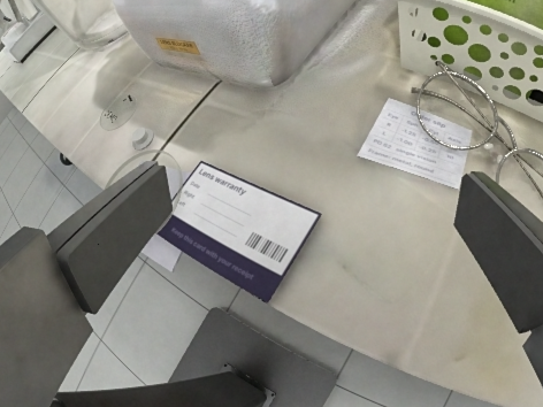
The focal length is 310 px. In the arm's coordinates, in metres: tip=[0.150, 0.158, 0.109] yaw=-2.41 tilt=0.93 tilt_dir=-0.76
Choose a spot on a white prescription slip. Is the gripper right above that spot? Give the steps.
White prescription slip: pixel (390, 144)
Where the gripper would land: (329, 269)
Gap right in the picture ≈ 0.038 m
Gap up in the picture ≈ 0.078 m
Picture right, in the arm's axes = (cos(yaw), sin(yaw)) = (cos(-2.41), sin(-2.41)) = (-0.744, -0.668)
Picture up, in the arm's axes = (-sin(yaw), cos(yaw)) = (0.668, -0.744)
Move = gap right × picture right + gap up × picture up = 0.038 × (-0.744, -0.668) + 0.078 × (0.668, -0.744) = (0.024, -0.083) m
Goal = tip + move = (0.150, 0.158) + (0.024, -0.083) = (0.174, 0.075) m
Length of the move = √(0.024² + (-0.083)²) = 0.086 m
Lined up (within 0.02 m)? 0.086 ≥ 0.02, so no
